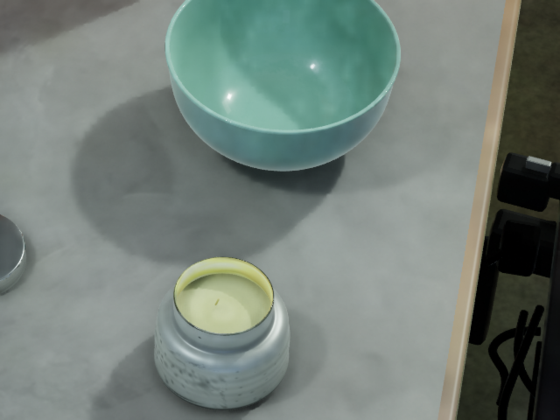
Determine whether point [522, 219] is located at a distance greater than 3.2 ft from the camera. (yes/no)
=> Yes.
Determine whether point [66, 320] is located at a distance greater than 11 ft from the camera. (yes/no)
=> No.
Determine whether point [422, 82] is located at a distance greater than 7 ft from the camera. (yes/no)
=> No.
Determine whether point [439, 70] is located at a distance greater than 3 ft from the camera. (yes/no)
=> Yes.
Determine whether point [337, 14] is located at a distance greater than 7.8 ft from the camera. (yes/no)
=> No.
